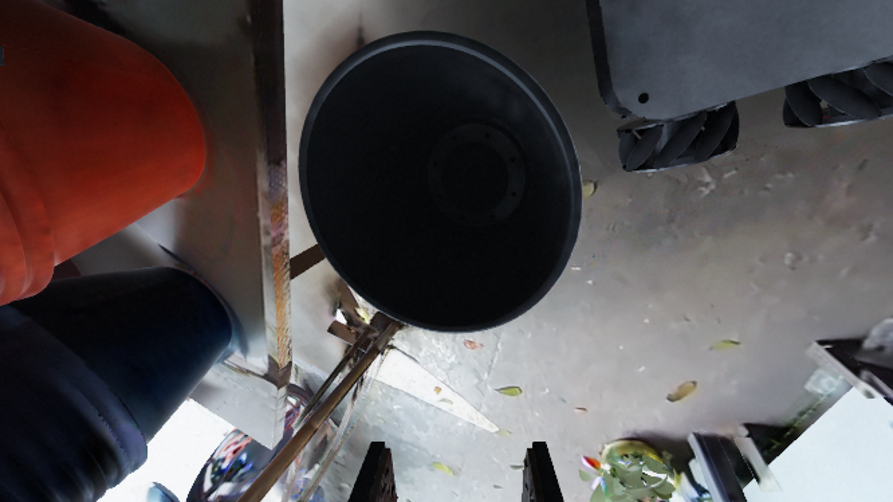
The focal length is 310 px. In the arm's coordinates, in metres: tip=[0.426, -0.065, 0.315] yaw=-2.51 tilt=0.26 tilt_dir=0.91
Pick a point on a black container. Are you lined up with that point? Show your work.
Black container: at (400, 136)
Spot straight below the gripper: (534, 195)
Gap right in the picture ≈ -0.182 m
Gap up in the picture ≈ 0.074 m
Picture right, in the arm's axes = (cos(yaw), sin(yaw)) = (cos(-2.51), sin(-2.51)) = (-0.807, -0.590)
Picture up, in the arm's axes = (-sin(yaw), cos(yaw)) = (0.590, -0.807)
Move = gap right * picture right + gap up * picture up = -0.182 * (-0.807, -0.590) + 0.074 * (0.590, -0.807) = (0.191, 0.048) m
Target = tip + move = (0.426, -0.065) + (0.191, 0.048) = (0.617, -0.017) m
Distance to move = sqrt(0.191^2 + 0.048^2) = 0.197 m
Lined up (within 0.02 m)? 0.197 >= 0.02, so no
